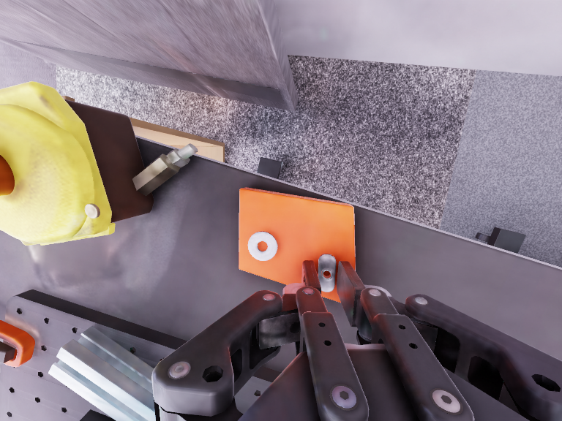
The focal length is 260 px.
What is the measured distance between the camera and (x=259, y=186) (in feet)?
0.607

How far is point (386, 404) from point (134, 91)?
4.038 feet

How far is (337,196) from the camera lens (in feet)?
3.198

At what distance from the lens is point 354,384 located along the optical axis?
6.9cm

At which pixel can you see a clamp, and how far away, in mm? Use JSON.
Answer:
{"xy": [6, 333], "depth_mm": 204}

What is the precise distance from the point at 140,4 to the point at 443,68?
2.938 feet

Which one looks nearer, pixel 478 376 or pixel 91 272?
pixel 478 376

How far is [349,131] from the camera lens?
0.934m

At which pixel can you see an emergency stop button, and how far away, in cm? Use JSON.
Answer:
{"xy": [71, 176], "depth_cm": 12.3}

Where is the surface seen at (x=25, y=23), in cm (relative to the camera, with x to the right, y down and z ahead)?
(-59.1, -43.3, 60.8)

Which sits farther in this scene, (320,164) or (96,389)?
(320,164)

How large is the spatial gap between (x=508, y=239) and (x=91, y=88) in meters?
1.601

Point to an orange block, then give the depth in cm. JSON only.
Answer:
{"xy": [317, 228], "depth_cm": 16.7}

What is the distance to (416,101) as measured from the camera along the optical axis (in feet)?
2.923

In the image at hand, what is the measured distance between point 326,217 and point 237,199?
0.066 meters

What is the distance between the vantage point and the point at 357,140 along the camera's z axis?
93.6cm

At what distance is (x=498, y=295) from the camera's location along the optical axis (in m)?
0.174

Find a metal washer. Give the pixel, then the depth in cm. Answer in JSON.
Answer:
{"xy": [263, 253], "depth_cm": 17.1}

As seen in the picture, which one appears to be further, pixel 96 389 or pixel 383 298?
pixel 96 389

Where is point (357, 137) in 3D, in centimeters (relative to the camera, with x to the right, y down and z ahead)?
(27.2, -26.2, 93.4)

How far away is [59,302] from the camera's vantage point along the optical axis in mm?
215

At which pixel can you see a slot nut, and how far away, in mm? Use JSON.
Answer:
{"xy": [328, 286], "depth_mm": 168}
